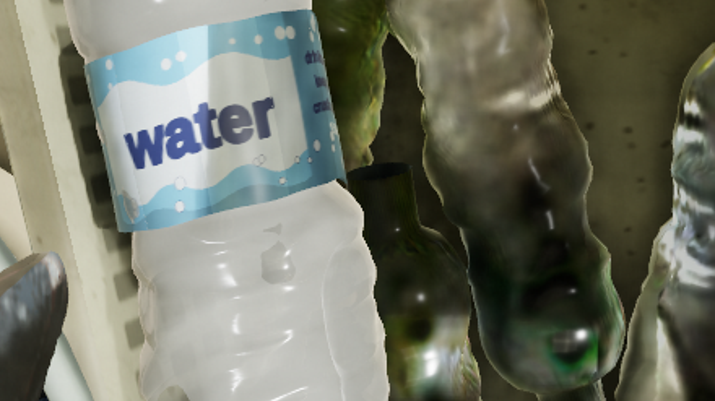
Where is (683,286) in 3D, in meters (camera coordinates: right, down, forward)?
(0.125, 0.033, 0.415)

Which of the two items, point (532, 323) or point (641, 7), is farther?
point (641, 7)

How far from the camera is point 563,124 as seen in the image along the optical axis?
0.43 m

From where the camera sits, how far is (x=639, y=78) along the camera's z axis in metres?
0.46

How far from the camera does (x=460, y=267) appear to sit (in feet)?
1.43

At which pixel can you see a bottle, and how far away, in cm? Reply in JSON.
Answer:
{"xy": [535, 247], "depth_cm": 42.3}

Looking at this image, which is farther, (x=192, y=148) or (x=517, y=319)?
(x=517, y=319)

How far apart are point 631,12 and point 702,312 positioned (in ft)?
0.44

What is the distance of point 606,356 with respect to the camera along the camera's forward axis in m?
0.43

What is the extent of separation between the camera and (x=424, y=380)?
423mm

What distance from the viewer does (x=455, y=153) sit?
0.42 m

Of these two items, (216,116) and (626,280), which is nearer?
(216,116)

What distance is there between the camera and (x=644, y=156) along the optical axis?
0.47 meters

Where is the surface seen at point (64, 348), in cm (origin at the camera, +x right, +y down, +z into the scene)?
(-10.5, 5.3, 38.6)

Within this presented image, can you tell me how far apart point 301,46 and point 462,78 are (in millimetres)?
74

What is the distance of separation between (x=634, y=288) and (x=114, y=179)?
9.17 inches

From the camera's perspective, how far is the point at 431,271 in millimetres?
421

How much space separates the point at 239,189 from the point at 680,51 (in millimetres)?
210
